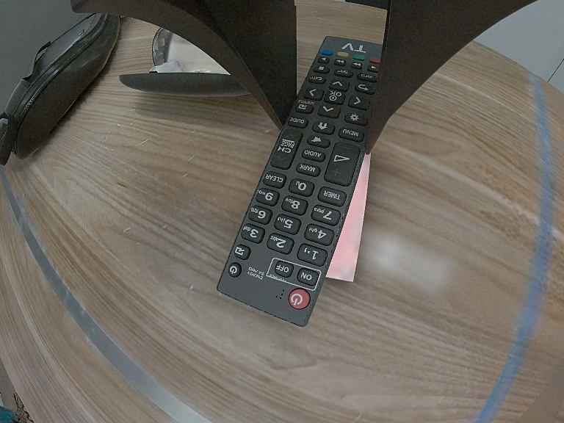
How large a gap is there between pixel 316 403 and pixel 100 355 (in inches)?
7.28

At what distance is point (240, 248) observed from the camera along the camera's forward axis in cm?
10.6

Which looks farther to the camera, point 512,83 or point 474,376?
point 512,83

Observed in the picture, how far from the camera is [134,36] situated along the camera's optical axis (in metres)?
0.321

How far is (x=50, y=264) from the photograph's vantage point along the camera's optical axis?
198 millimetres

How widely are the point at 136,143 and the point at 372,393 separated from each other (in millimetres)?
289

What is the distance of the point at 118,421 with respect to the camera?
0.133 metres

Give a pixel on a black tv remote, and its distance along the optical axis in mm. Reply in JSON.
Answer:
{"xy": [283, 242], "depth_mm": 103}

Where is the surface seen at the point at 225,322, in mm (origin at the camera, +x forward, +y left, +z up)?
(150, 37, -73)

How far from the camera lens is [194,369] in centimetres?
14.3

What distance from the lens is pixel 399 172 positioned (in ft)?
0.527

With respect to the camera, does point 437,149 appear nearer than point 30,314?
Yes

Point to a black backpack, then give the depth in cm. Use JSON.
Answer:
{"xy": [37, 104], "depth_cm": 21.2}

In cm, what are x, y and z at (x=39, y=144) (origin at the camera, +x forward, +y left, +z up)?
(26.6, 40.3, 11.2)

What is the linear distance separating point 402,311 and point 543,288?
12.8 cm

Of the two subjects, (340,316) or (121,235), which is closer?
(340,316)

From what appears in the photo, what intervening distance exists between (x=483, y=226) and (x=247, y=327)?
0.176m

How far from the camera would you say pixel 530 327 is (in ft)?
0.343

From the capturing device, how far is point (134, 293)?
168 mm
